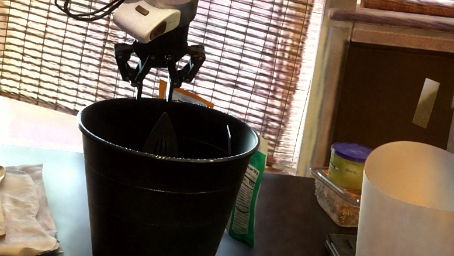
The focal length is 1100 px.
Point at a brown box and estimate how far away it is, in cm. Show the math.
Pixel: (422, 116)
Edge pixels: (418, 125), (433, 80)
Size in pixels = √((433 - 418)² + (125 - 80)²) = 47 px
Actual size ≈ 9.1 cm
Distance = focal length · actual size / size in pixels = 1100 · 9.1 / 47 = 213.0 cm
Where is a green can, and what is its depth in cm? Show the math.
Pixel: (350, 169)
Edge pixels: (342, 186), (349, 160)
Size in pixels = √((349 - 342)² + (186 - 160)²) = 27 px
Actual size ≈ 5.4 cm
Distance = focal length · actual size / size in pixels = 1100 · 5.4 / 27 = 220.0 cm
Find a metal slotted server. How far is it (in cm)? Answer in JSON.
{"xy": [160, 128], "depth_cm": 177.4}
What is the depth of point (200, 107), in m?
1.782
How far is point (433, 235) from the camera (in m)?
1.342
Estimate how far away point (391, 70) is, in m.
2.828
